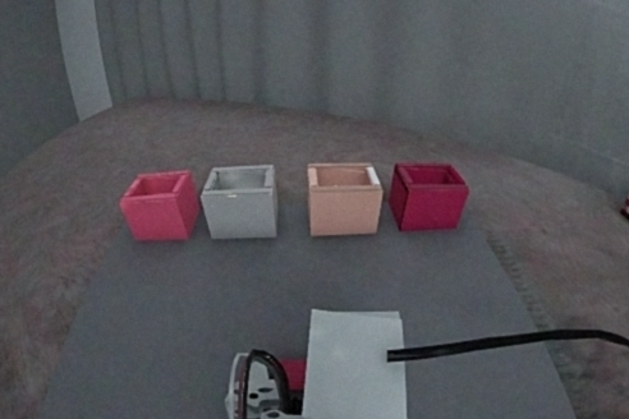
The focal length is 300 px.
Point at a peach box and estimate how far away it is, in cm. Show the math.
Pixel: (339, 199)
Opposite edges: (308, 199), (382, 199)
Span in pixels = 382 - 308 = 74 px
Physical span ≈ 6.3 cm
Distance from the camera = focal length · physical span / span in pixels = 300 · 6.3 / 74 = 25.5 cm
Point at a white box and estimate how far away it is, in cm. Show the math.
Pixel: (238, 201)
Opposite edges: (202, 203), (277, 200)
Span in pixels = √((277 - 202)² + (203 - 200)²) = 75 px
Physical span ≈ 6.6 cm
Distance from the camera = focal length · physical span / span in pixels = 300 · 6.6 / 75 = 26.4 cm
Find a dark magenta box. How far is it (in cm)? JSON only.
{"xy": [408, 201], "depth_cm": 25.5}
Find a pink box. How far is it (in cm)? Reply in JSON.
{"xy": [157, 198], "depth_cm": 23.9}
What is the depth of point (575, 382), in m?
0.141
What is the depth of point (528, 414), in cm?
13.0
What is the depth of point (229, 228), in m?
0.263
